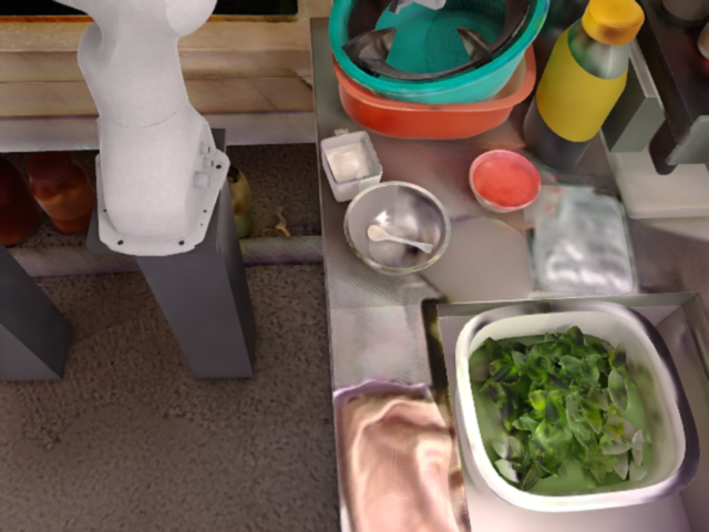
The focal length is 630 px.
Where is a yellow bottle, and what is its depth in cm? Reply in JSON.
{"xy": [550, 122], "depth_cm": 83.0}
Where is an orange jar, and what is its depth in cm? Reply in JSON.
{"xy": [79, 203], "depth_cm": 148.1}
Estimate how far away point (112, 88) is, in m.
0.705
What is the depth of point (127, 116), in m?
0.746
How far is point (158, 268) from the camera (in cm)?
104.9
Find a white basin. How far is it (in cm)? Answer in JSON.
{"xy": [675, 474], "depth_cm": 70.5}
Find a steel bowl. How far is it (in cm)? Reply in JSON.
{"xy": [399, 206], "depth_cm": 82.2}
